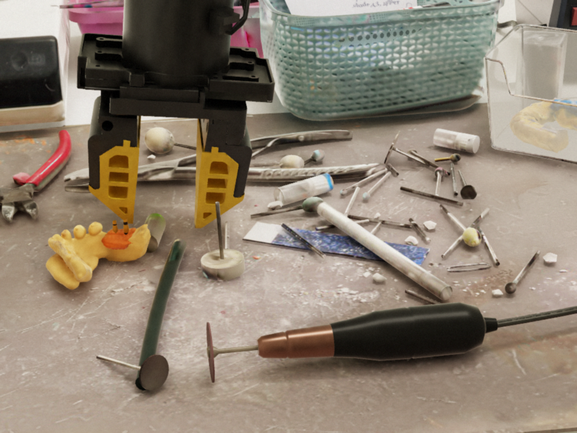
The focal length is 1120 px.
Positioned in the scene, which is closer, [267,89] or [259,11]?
[267,89]

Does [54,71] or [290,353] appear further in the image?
[54,71]

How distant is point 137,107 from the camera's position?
0.571m

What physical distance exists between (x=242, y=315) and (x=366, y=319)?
79mm

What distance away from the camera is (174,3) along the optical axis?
0.556m

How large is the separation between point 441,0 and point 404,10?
0.142 meters

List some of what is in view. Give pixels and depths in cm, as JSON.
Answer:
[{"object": "rotary grinder", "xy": [421, 322], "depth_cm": 51.0}, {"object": "small white vial", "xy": [450, 141], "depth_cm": 74.0}, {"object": "silvery rod", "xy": [346, 222], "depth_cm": 63.0}, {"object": "yellow dental cast", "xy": [80, 256], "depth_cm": 59.9}, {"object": "mounted stone", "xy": [297, 162], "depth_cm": 71.0}, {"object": "dark green rod", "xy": [180, 248], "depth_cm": 61.2}]

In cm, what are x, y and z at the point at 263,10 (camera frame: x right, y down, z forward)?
(-1.8, -14.9, 81.1)

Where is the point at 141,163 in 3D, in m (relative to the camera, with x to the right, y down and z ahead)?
(-0.097, -0.035, 0.739)

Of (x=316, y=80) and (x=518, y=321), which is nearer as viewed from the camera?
(x=518, y=321)

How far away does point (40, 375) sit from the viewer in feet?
1.703

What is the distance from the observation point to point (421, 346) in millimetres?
510

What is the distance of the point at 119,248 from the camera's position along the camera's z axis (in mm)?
606

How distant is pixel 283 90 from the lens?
31.16 inches

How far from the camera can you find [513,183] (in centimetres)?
69.8

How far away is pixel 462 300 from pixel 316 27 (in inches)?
10.13

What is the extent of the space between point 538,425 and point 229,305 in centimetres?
17.2

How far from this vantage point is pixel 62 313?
569 millimetres
